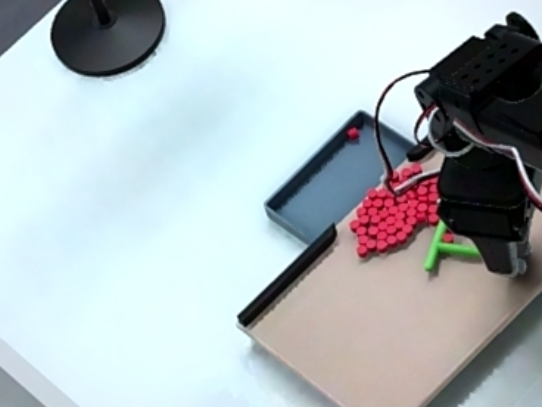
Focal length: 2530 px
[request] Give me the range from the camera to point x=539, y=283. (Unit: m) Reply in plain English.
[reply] The camera is separated from point x=539, y=283 by 1.36 m.
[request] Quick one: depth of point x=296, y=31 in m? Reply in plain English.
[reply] The distance from the camera to point x=296, y=31 is 1.51 m.
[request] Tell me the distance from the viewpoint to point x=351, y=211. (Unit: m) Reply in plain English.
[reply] Relative to the camera, point x=351, y=211 sits at a depth of 1.43 m.
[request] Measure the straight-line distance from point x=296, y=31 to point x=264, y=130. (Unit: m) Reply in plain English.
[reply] Between point x=296, y=31 and point x=264, y=130, the distance is 0.07 m.
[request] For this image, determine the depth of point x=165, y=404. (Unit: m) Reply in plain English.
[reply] The estimated depth of point x=165, y=404 from the camera is 1.38 m.
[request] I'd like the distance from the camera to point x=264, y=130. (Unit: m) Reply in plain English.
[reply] The camera sees point x=264, y=130 at a depth of 1.48 m.
